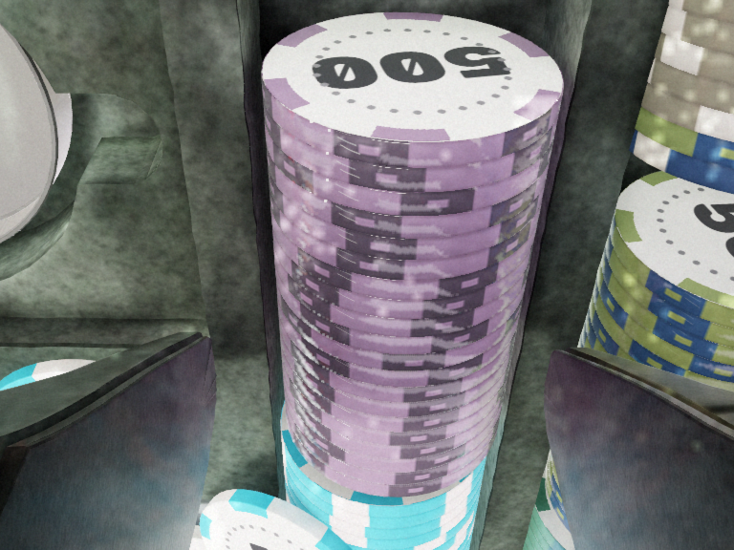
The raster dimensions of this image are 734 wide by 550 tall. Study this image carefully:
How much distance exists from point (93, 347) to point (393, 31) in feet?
0.231

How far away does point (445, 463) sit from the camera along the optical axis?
0.409 ft

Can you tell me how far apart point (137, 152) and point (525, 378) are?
0.076 metres

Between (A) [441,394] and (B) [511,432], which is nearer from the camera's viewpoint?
(A) [441,394]

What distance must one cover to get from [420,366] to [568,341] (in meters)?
0.034

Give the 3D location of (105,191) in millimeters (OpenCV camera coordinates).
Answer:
(-40, -13, 118)

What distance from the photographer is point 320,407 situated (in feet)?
0.393

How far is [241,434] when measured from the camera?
0.144 m

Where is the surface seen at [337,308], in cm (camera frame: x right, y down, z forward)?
(-0.4, 0.5, 10.4)

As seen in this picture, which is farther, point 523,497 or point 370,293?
point 523,497

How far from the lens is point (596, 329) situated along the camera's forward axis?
12.9 cm

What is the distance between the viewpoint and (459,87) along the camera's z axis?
0.096 m

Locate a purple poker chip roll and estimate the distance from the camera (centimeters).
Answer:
[417, 88], 9.6 centimeters

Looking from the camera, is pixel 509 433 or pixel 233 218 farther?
pixel 509 433

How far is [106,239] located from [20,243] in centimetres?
2.4

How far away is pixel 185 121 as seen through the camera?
0.103 m

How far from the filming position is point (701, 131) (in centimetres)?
9.3

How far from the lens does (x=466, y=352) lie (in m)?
0.109
